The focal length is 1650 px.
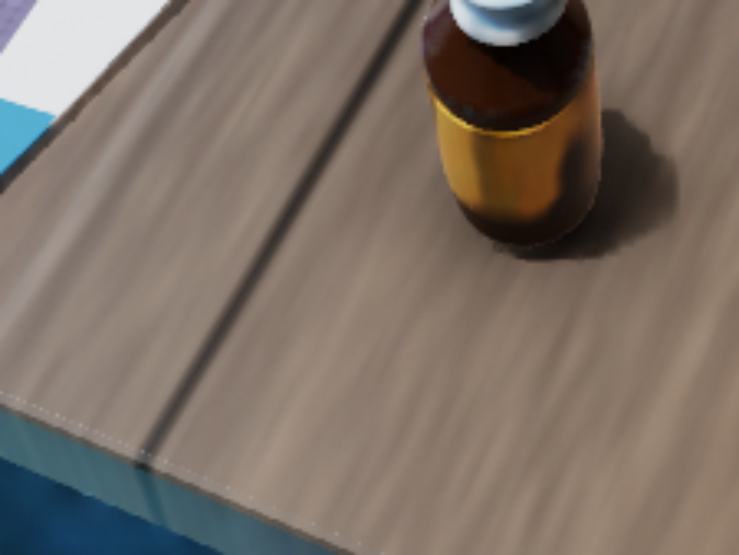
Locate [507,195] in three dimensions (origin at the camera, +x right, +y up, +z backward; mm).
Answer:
(21, 12, -244)

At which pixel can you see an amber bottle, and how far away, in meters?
[507,139], 0.233 meters

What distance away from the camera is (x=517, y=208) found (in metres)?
0.247

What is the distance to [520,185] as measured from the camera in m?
0.242

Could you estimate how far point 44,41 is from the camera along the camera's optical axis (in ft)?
0.918

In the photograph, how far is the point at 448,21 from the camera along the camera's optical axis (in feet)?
0.758

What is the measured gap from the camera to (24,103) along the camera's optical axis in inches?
10.77

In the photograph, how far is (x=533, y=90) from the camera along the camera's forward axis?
0.229m

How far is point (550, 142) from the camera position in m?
0.237

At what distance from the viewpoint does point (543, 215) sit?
0.249m
